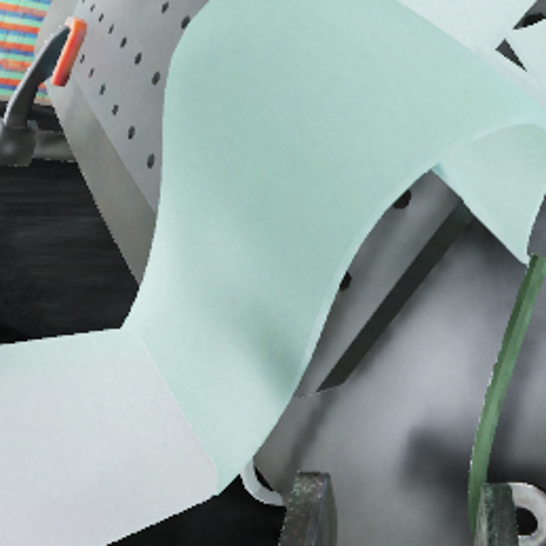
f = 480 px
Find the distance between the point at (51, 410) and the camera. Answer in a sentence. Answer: Measured from the camera, the point at (51, 410) is 6.1 centimetres away.
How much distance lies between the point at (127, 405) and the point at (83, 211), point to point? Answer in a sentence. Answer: The distance separating the point at (127, 405) and the point at (83, 211) is roughly 35.3 centimetres.
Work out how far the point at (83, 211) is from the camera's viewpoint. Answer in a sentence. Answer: From the viewpoint of this photo, the point at (83, 211) is 38.4 centimetres away.
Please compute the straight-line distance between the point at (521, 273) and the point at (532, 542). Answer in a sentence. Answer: The distance of the point at (521, 273) from the point at (532, 542) is about 6.7 centimetres.
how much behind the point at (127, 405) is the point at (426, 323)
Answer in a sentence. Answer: Subtracting the depth of the point at (127, 405) from that of the point at (426, 323) gives 4.7 centimetres.
